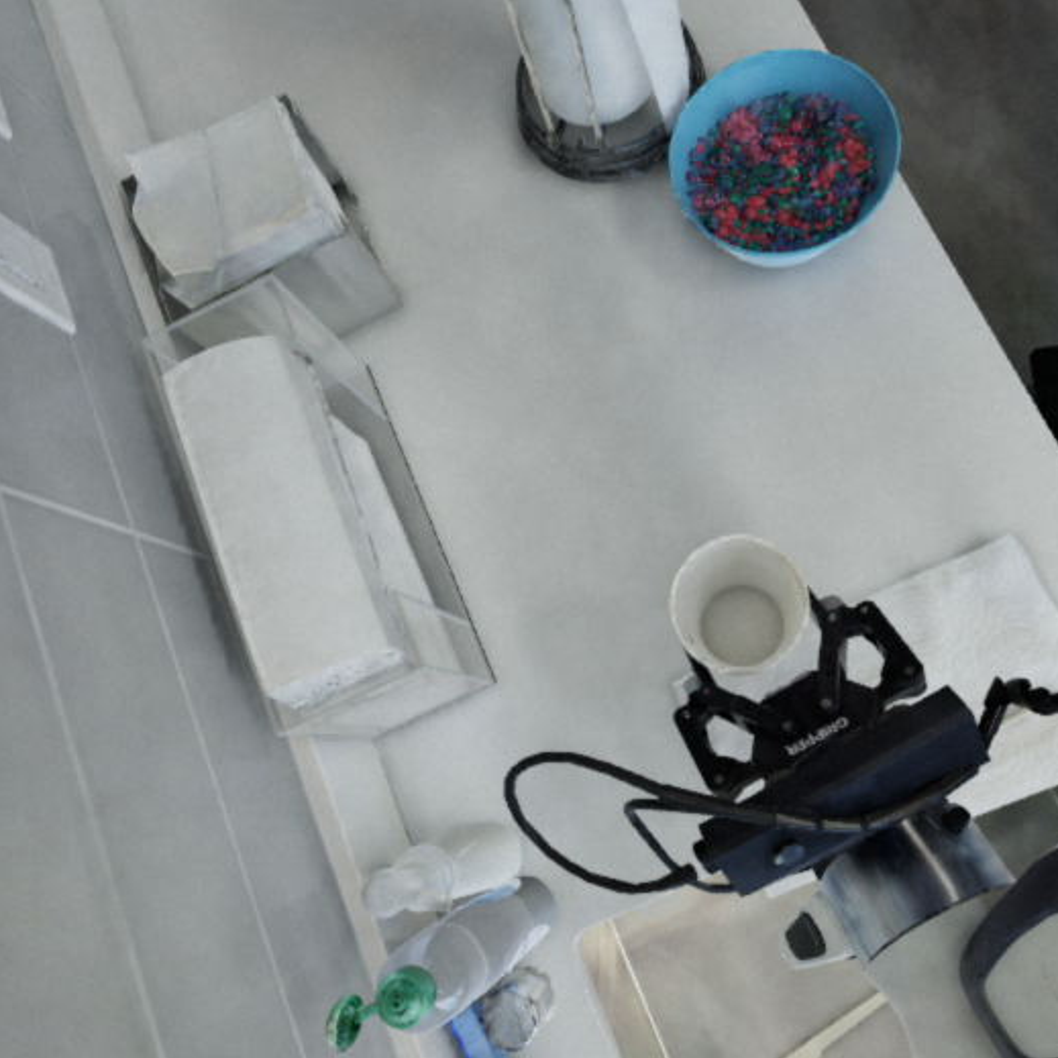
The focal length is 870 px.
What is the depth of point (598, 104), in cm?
70.4
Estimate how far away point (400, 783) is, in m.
0.706
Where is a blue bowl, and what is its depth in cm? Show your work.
Pixel: (849, 84)
Opposite edges: (709, 78), (859, 228)
Size in the image = √((859 - 709)² + (228 - 78)²) = 212 px
True size ≈ 17.0 cm
Depth = focal length × true size / size in the image = 870 × 17.0 / 212 = 69.8 cm
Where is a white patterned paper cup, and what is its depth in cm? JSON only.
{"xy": [736, 592], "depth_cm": 63.7}
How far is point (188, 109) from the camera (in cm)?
84.5
